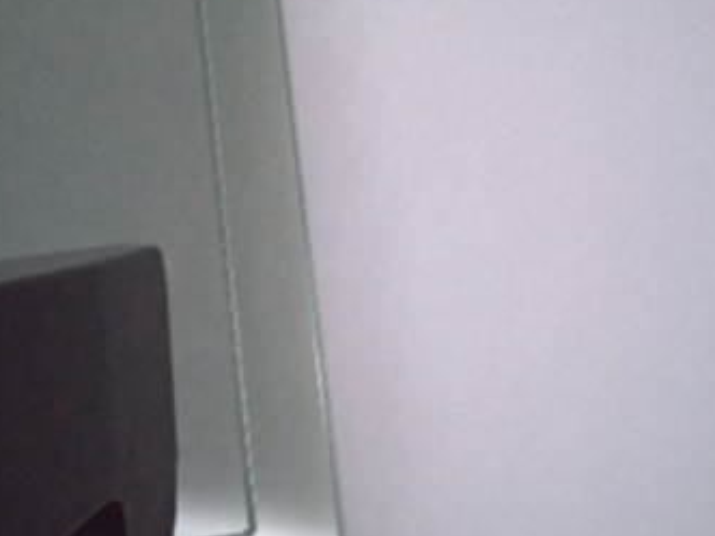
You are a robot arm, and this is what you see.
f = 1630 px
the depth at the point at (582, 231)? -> Roughly 25.7 cm.
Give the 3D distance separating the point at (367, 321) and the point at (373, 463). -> Roughly 2.2 cm.
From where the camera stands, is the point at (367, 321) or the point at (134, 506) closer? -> The point at (134, 506).
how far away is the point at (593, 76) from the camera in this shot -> Roughly 26.0 cm.
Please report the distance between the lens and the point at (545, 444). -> Roughly 25.4 cm.
